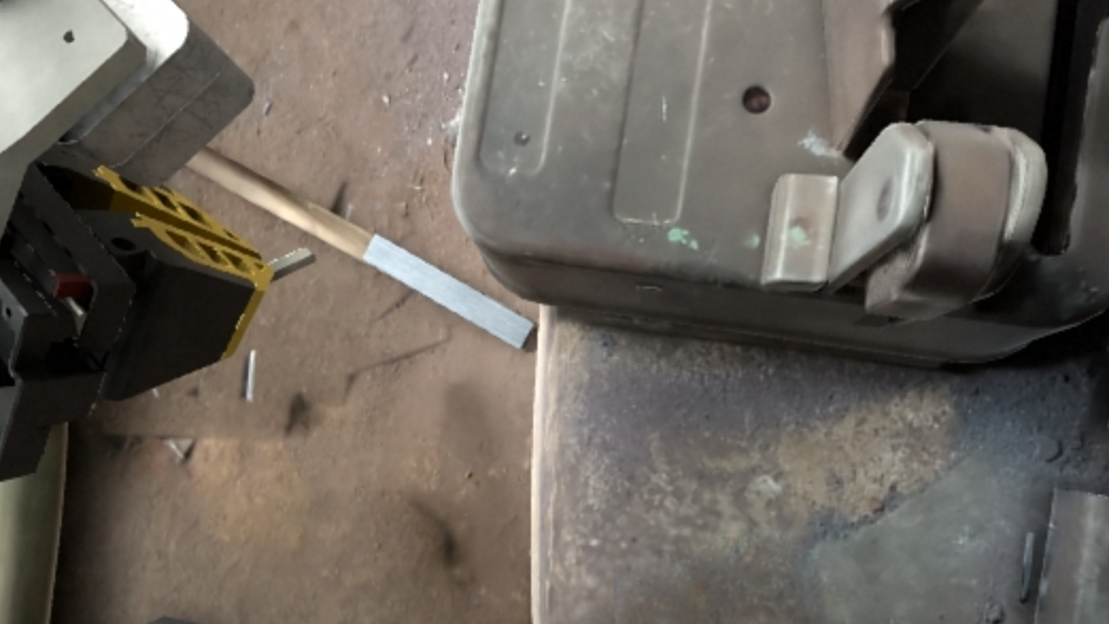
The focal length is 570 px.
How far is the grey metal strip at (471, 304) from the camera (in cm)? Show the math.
Physical size ≈ 15.3 cm
Endpoints: (368, 246), (528, 337)
Size in the image = √((528 − 368)² + (337 − 246)²) = 184 px
Depth = focal length × physical size / size in the image = 570 × 15.3 / 184 = 47.4 cm
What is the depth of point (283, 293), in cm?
48.0
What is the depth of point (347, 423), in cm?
47.0
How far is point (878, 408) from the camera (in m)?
0.288
